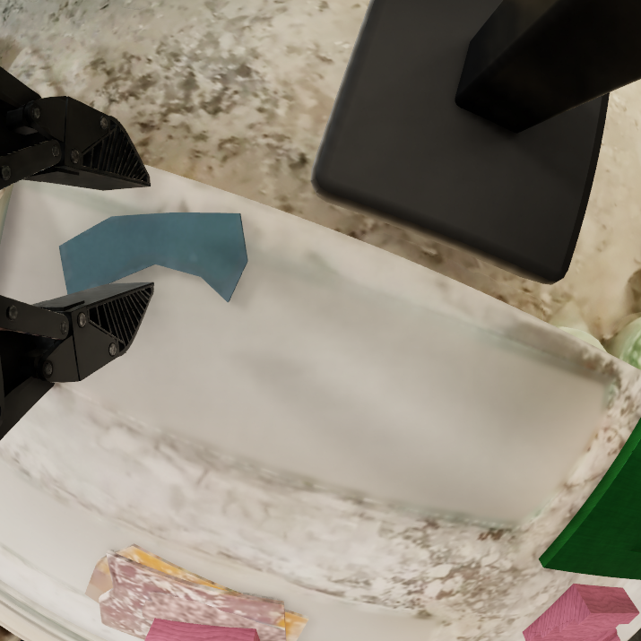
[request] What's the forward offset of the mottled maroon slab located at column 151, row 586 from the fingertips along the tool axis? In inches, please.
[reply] 0.7
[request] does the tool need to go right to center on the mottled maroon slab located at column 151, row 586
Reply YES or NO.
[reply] NO
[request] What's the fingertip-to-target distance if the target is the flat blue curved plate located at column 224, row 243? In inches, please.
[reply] 1.8
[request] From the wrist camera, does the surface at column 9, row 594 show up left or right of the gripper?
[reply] left
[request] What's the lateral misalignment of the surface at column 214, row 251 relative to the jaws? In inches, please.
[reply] 1.5 right
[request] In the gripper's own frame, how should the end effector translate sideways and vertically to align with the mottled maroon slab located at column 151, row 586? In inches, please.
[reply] 1.3 left, 10.2 down
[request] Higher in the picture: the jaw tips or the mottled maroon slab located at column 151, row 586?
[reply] the jaw tips
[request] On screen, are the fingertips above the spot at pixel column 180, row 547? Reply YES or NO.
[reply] YES
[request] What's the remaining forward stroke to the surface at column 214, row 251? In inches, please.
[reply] 0.7
